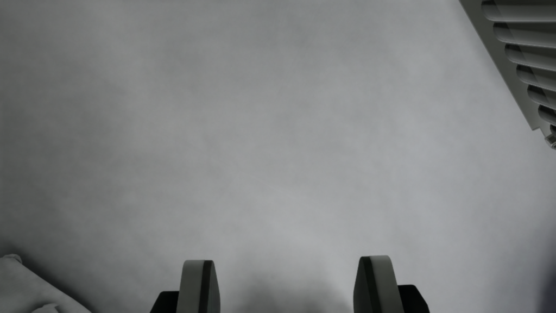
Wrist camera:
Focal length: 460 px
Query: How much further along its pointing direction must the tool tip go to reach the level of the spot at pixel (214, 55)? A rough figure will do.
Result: 18 centimeters
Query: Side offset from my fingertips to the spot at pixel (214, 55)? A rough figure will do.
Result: Left by 4 centimeters
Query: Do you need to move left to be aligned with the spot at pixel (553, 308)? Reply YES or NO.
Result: NO
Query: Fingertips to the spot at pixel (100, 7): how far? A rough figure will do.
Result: 22 centimeters
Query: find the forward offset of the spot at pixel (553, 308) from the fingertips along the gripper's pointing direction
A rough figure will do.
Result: 10 centimeters
